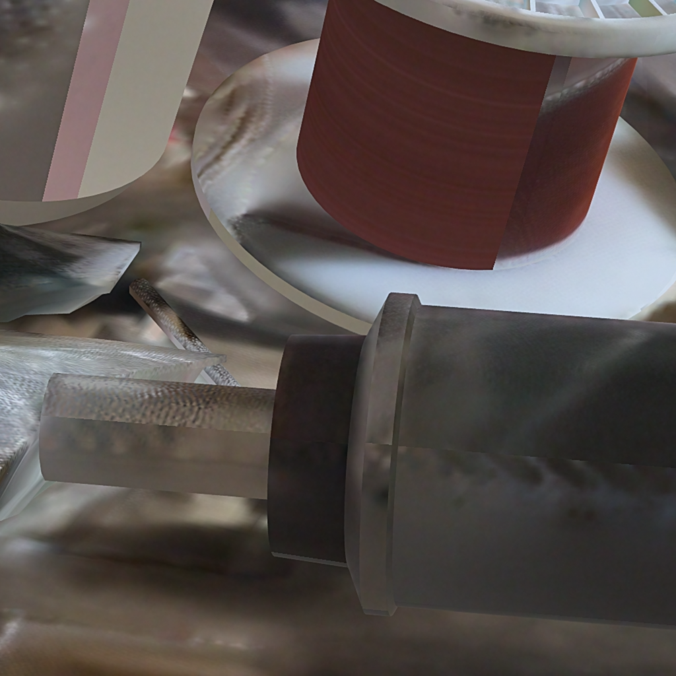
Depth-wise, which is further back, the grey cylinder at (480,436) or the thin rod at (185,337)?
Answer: The thin rod.
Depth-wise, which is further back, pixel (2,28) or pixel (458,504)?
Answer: Pixel (2,28).
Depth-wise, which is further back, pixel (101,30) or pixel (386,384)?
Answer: Pixel (101,30).
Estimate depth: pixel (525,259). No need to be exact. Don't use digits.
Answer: Sixty-three centimetres.
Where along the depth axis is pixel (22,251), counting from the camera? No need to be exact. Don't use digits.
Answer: Sixty-two centimetres.
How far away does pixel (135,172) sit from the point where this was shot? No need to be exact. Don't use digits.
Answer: Sixty-six centimetres.
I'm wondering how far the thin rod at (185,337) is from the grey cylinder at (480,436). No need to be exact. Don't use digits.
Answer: Thirteen centimetres.
